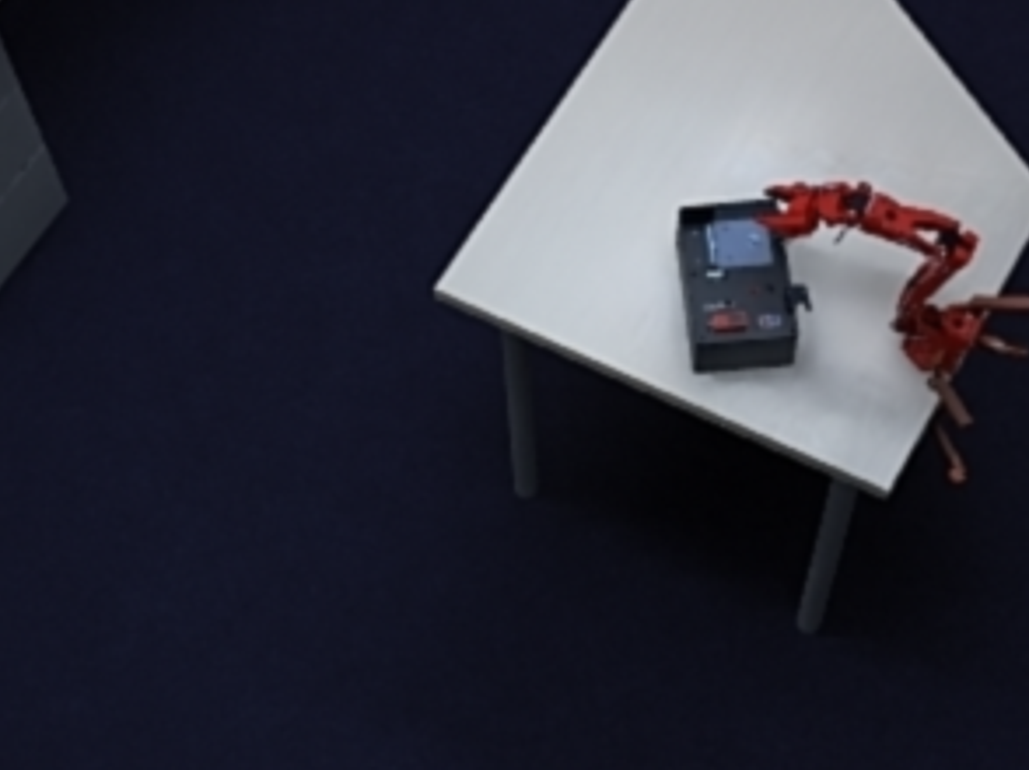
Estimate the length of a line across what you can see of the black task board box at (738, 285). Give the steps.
Physical span ≈ 16.3 cm
Endpoints: (682, 293), (790, 279)
Apparent span = sqrt((790 - 682)^2 + (293 - 279)^2) = 109 px
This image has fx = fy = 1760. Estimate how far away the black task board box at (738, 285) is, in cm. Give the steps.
Depth = focal length * physical span / apparent span = 1760 * 16.3 / 109 = 263.2 cm
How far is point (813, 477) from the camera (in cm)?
343.3
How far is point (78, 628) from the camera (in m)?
3.424
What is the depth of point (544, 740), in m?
3.252
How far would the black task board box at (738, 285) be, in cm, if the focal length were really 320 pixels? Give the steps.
Depth = focal length * physical span / apparent span = 320 * 16.3 / 109 = 47.9 cm
